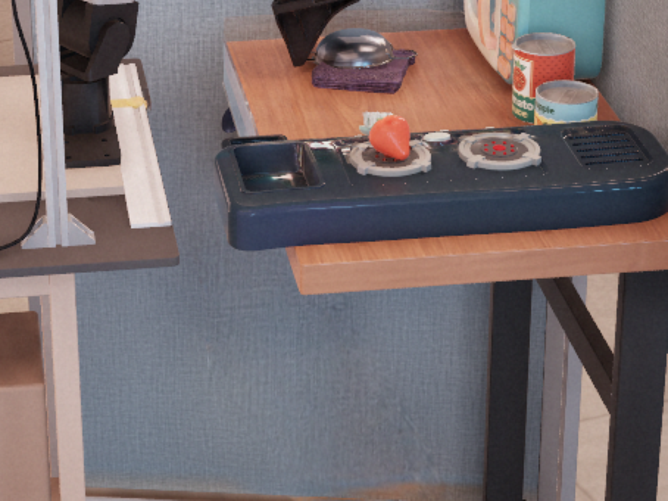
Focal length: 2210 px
[request] Determine whether the red toy fruit at (392, 134) is narrower than 0.061 meters.
[reply] yep
[request] distance camera the red toy fruit at (392, 134)
Use metres. Answer in a sentence.
[reply] The camera is 2.18 meters from the red toy fruit at (392, 134).
